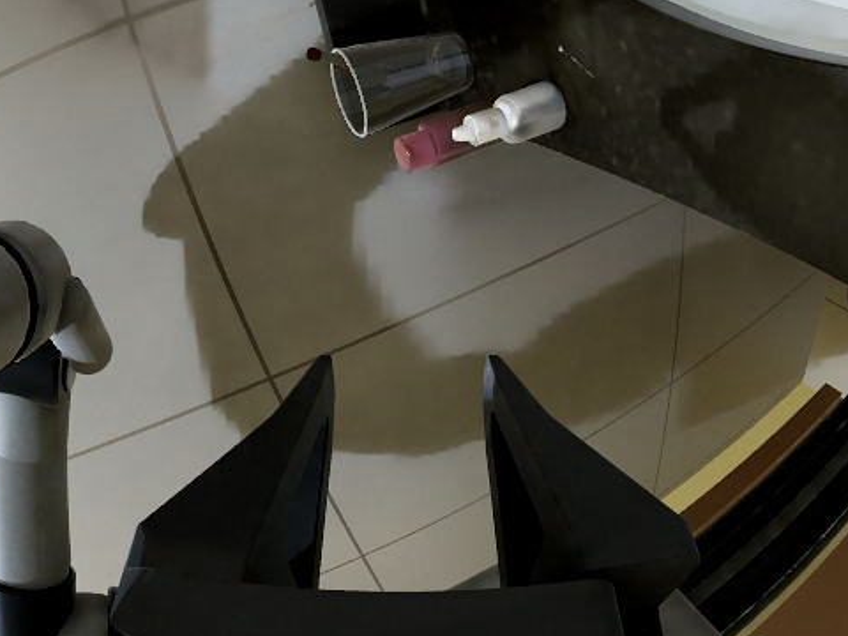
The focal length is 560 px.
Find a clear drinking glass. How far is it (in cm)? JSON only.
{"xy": [394, 96], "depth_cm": 37.6}
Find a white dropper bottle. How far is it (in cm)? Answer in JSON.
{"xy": [543, 113], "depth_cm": 31.2}
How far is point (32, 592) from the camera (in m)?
0.28
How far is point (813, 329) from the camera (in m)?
1.07
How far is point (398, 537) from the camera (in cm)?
71.2
